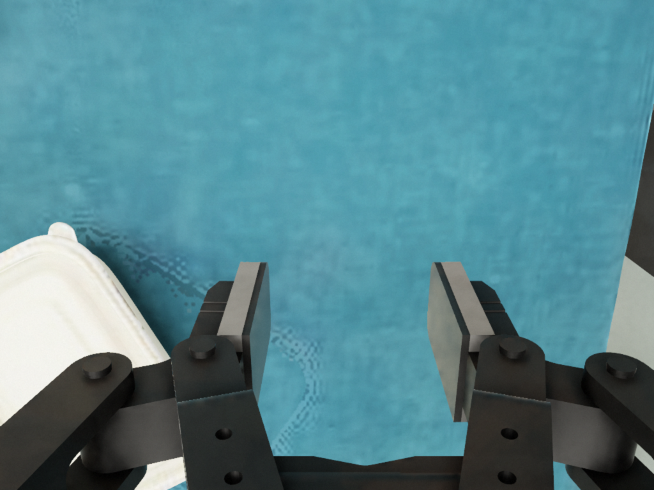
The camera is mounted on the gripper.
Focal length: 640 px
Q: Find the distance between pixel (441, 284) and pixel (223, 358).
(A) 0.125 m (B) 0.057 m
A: B
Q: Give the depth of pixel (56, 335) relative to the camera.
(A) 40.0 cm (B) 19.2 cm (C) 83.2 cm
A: A
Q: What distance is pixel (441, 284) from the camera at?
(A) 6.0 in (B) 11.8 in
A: A
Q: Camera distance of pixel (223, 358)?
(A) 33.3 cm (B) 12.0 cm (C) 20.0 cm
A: B
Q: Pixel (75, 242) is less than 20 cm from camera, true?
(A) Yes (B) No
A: B
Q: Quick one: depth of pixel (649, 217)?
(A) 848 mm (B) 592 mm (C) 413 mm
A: B
